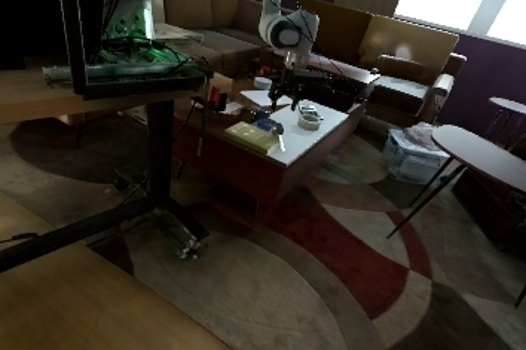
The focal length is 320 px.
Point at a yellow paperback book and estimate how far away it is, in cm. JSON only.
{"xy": [263, 141], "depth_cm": 129.6}
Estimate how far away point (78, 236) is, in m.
1.173
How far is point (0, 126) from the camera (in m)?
1.878
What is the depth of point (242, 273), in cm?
130.9
